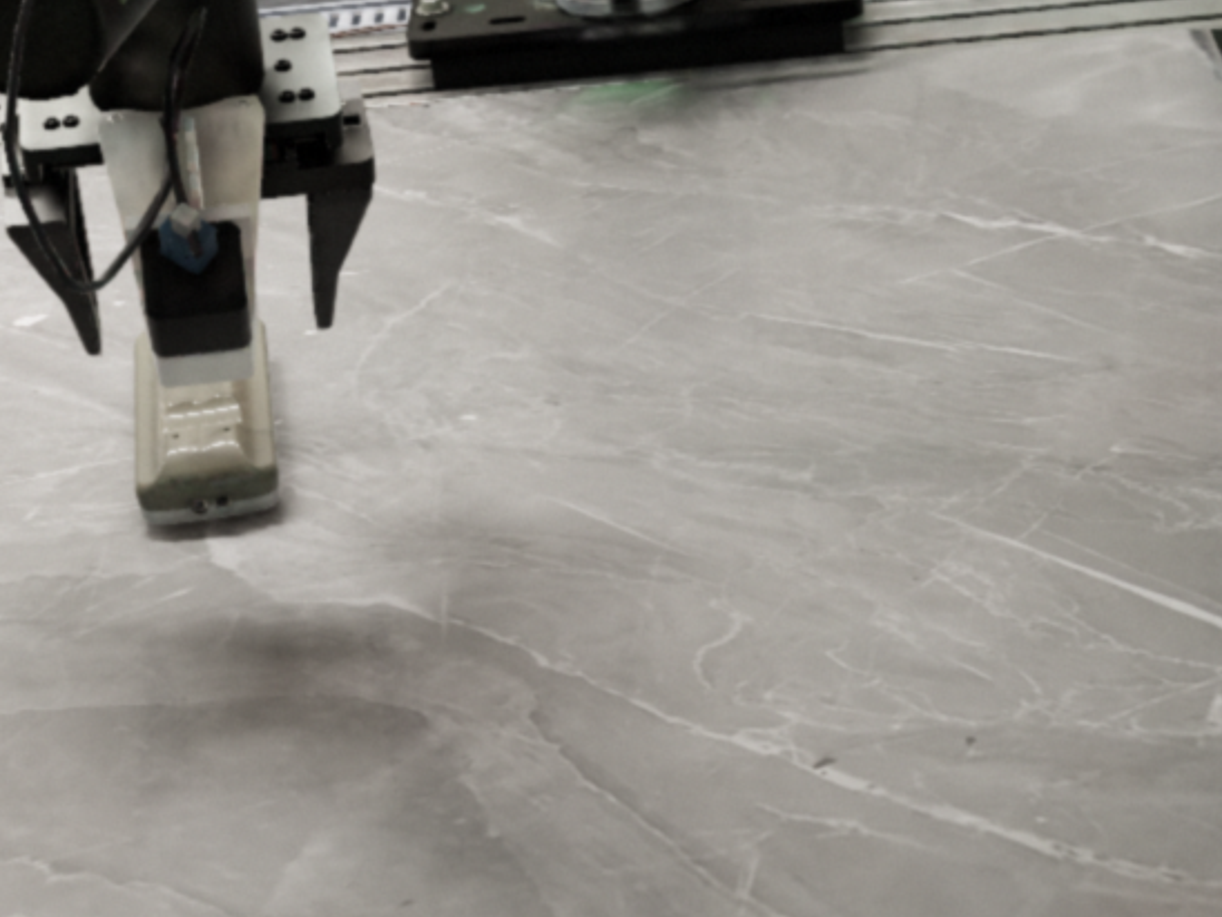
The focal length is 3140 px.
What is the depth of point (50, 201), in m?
1.007
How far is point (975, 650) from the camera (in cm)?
92.0
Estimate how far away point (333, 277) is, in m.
1.034
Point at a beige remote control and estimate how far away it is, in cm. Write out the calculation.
Location: (190, 440)
Edge pixels: (134, 429), (274, 416)
Size in the image = √((274 - 134)² + (429 - 416)²) = 141 px
Real size ≈ 4.9 cm
Distance = focal length · real size / size in the image = 3140 · 4.9 / 141 = 109.1 cm
